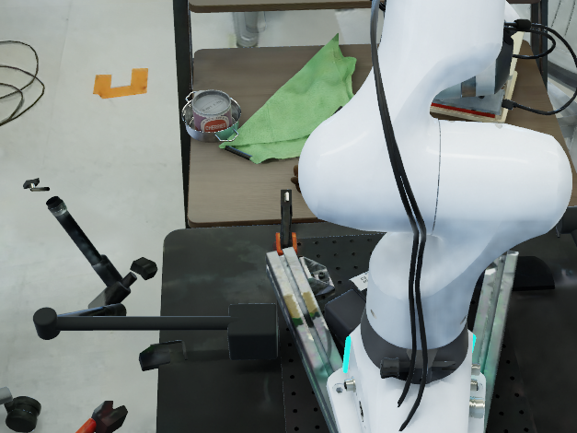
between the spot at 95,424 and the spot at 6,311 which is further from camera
The farther one is the spot at 6,311.
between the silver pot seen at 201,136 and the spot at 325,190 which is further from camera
The farther one is the silver pot seen at 201,136.
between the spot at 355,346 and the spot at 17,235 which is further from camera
The farther one is the spot at 17,235.
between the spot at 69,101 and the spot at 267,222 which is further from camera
The farther one is the spot at 69,101.
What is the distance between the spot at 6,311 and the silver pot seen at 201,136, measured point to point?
It comes to 0.90m.
